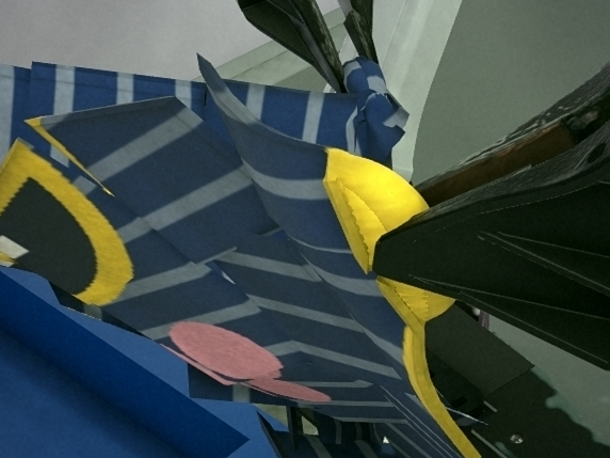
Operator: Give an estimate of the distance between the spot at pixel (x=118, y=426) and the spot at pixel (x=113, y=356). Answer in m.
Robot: approx. 0.05 m
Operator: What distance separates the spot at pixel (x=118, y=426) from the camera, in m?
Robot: approx. 1.37 m
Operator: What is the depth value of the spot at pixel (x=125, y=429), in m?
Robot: approx. 1.37 m
